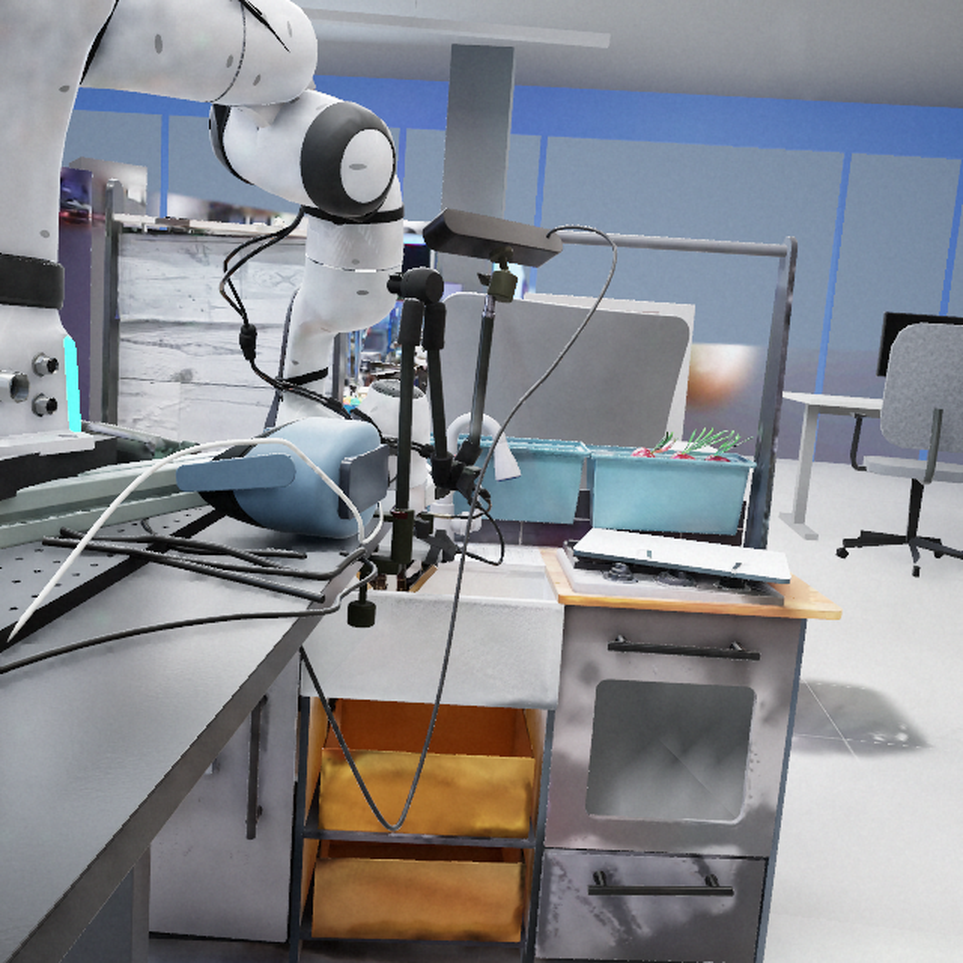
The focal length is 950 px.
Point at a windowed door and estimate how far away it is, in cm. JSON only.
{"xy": [631, 736], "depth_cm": 133.2}
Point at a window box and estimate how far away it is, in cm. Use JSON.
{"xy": [676, 483], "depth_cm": 150.0}
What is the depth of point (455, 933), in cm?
134.6
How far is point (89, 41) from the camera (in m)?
0.67
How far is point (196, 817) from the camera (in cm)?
130.0
